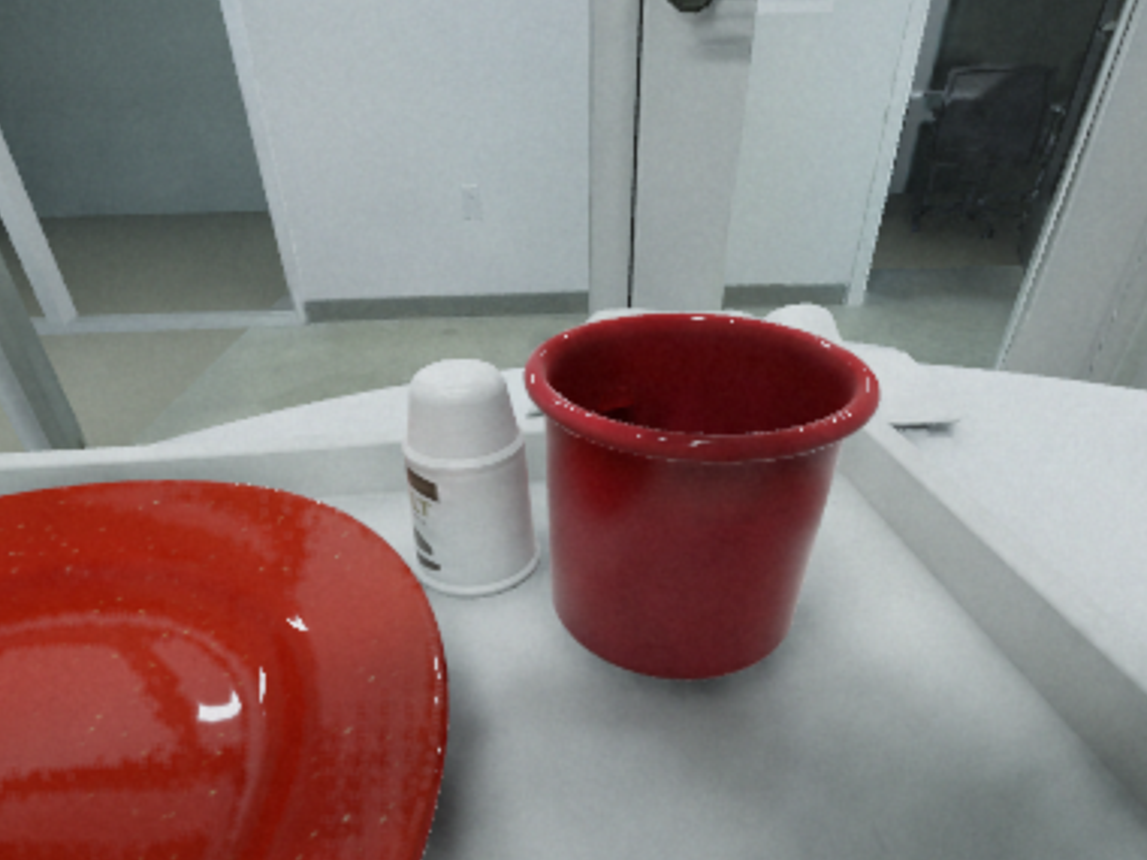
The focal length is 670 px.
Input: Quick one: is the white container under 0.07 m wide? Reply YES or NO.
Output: YES
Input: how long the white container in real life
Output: around 0.077 m
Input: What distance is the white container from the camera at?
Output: around 0.206 m
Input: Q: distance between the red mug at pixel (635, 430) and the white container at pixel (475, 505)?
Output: around 0.076 m
